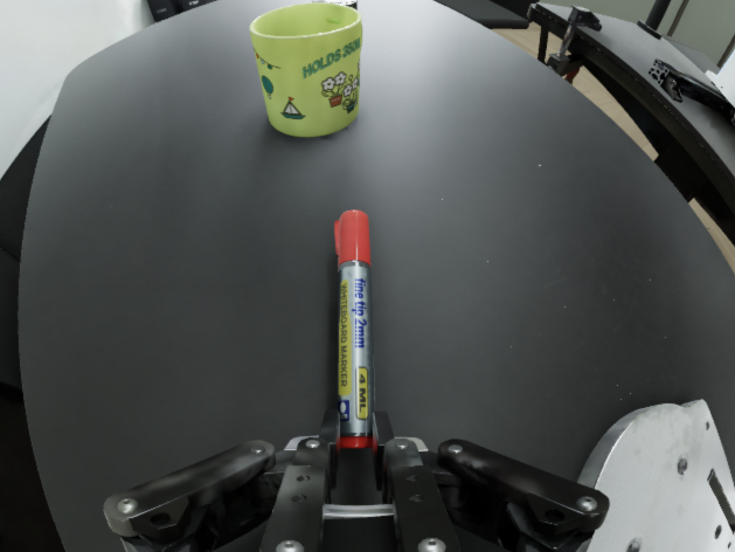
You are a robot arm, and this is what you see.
[request] Is it the case that the marker located at 354,358 lies farther from the camera than the yellow green mug located at 311,54? (Y/N)
[reply] N
[request] Is it the case that the spot at pixel 358,280 lies farther from the camera than the spot at pixel 242,149? (Y/N)
[reply] N
[request] Is it the case that the spot at pixel 326,70 lies farther from the camera than the spot at pixel 555,402? (Y/N)
[reply] Y
[request] Is it the case that the spot at pixel 346,516 lies farther from the camera than the spot at pixel 475,78? (Y/N)
[reply] N
[request] Can you tell how far the spot at pixel 663,415 is from the camera? A rough figure will do.
[reply] approx. 15 cm
[request] Straight-line distance, the spot at pixel 663,415 to the spot at pixel 326,70? A rough figure will do.
[reply] approx. 34 cm
[request] Estimate how far the yellow green mug located at 311,54 lies from the marker located at 354,358 in the physical scene. A rough figure will do.
[reply] approx. 20 cm
